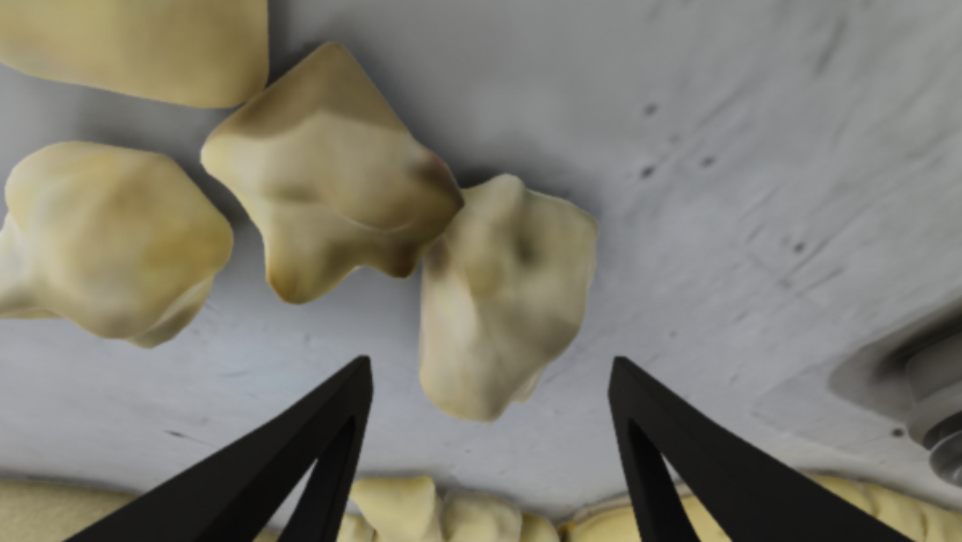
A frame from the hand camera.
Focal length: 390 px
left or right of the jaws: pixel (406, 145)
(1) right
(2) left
2
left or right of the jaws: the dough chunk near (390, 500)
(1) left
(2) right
1
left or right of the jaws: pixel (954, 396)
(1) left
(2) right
2
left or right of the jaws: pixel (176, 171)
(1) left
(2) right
1
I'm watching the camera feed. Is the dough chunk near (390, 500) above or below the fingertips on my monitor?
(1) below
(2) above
1
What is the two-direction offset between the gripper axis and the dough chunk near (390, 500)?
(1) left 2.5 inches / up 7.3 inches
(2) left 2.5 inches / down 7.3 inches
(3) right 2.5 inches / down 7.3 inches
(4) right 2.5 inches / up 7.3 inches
2
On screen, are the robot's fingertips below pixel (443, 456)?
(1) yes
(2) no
2
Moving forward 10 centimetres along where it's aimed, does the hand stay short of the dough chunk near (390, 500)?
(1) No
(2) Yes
1
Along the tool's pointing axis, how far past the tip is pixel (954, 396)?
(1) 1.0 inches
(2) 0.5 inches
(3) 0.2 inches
1
